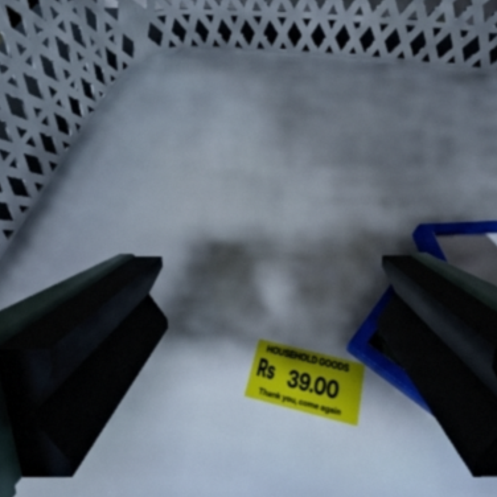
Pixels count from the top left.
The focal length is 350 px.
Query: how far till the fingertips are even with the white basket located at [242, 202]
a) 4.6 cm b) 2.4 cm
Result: a
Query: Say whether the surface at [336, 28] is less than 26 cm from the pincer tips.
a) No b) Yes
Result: b
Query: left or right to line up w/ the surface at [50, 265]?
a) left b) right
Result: a
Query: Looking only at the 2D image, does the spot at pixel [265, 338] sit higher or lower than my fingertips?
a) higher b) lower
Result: b
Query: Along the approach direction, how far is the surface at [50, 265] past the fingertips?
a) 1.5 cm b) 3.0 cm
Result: b
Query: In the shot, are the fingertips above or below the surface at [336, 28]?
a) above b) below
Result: b
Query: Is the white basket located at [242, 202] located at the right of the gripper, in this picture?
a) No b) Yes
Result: a
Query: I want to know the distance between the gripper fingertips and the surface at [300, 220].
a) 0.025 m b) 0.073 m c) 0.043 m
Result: c
